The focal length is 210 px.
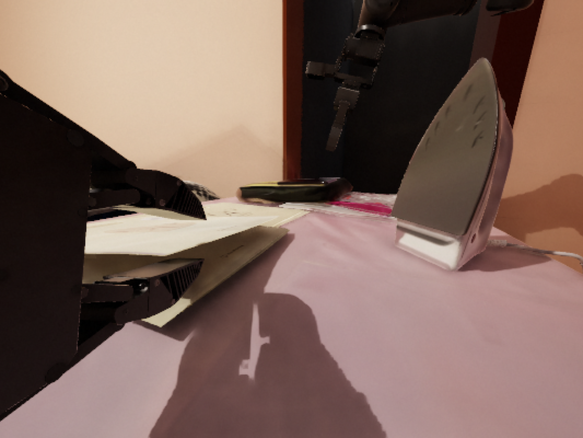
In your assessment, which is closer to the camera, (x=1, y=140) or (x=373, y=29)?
(x=1, y=140)

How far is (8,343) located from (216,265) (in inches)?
7.37

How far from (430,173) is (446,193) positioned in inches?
1.57

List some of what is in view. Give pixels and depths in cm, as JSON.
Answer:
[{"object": "clothes iron", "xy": [429, 221], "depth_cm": 27.5}, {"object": "cream bag", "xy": [112, 243], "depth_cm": 20.2}]

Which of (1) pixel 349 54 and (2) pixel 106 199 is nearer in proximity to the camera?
(2) pixel 106 199

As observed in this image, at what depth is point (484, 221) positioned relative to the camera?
0.298m

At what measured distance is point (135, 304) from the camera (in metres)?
0.104

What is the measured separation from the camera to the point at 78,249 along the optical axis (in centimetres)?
6.6

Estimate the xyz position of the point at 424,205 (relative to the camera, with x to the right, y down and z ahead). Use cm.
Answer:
(18.3, -1.9, 28.6)

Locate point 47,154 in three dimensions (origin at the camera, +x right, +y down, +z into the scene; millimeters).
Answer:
(-69, -18, 58)

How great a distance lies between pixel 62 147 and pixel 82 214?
2.1 centimetres

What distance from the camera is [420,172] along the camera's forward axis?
0.302 m

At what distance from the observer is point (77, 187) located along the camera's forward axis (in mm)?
66

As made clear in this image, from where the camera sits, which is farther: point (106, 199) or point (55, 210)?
point (106, 199)

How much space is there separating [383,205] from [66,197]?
0.578 metres

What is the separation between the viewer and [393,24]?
50.0 cm

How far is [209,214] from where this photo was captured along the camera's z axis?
1.762ft

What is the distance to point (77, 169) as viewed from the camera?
0.066 metres
